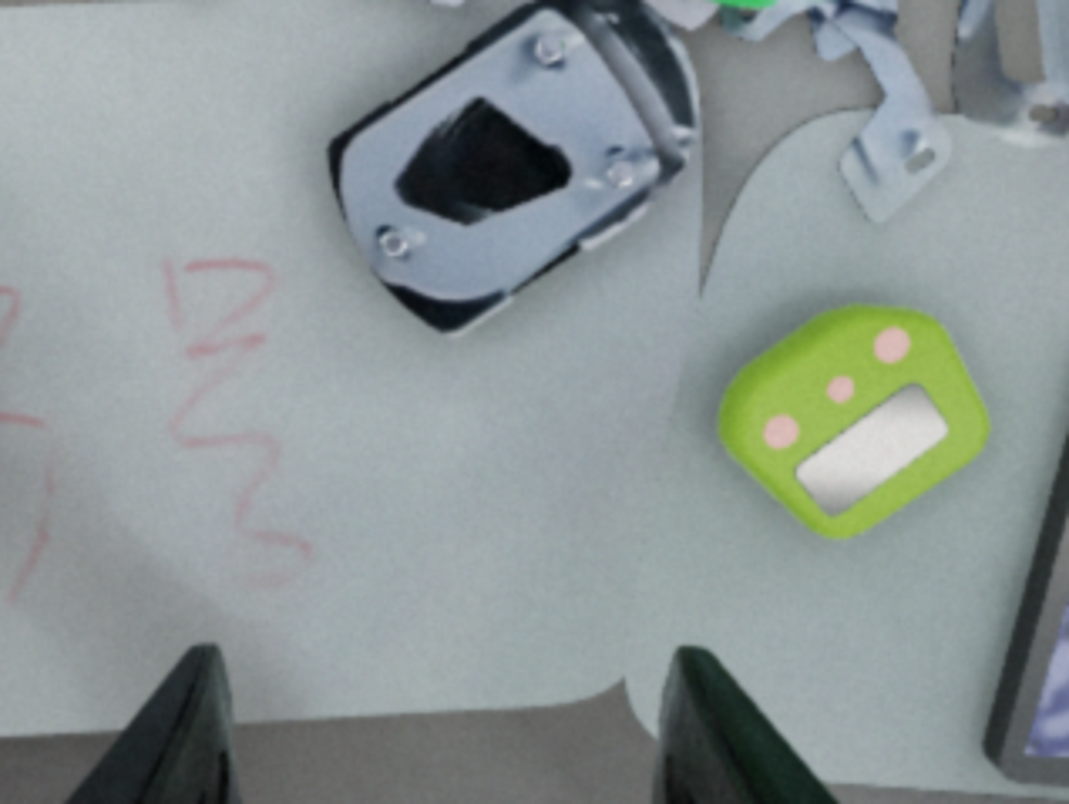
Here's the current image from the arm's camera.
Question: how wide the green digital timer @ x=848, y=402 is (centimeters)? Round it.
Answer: The green digital timer @ x=848, y=402: about 7cm.

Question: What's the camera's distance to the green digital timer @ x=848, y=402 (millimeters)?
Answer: About 276mm.

